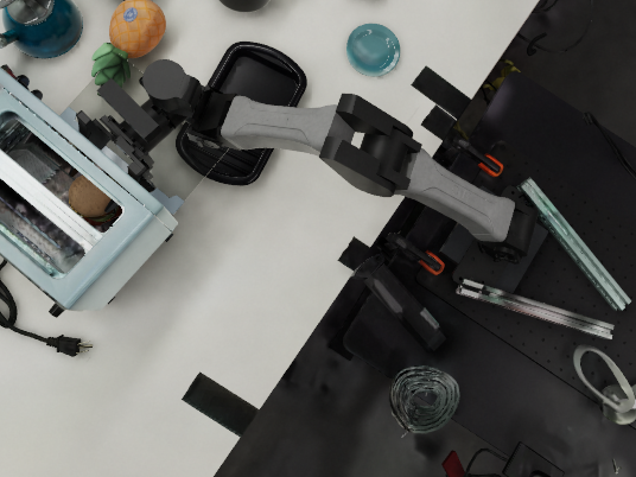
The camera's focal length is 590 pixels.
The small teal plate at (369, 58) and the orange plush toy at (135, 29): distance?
410 mm

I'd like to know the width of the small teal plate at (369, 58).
99 mm

